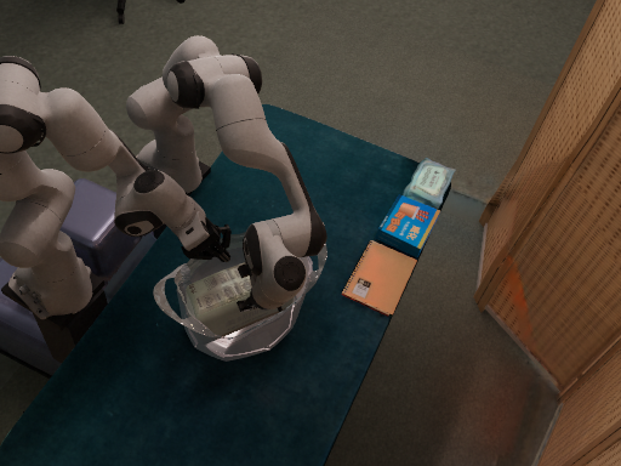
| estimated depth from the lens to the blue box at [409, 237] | 2.03m |
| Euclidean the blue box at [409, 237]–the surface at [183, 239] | 0.73m |
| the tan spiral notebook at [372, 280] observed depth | 1.97m |
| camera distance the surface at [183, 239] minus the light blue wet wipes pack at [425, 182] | -0.55m |
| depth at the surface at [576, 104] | 2.16m |
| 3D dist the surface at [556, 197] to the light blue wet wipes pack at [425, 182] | 0.42m |
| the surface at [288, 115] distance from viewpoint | 2.35m |
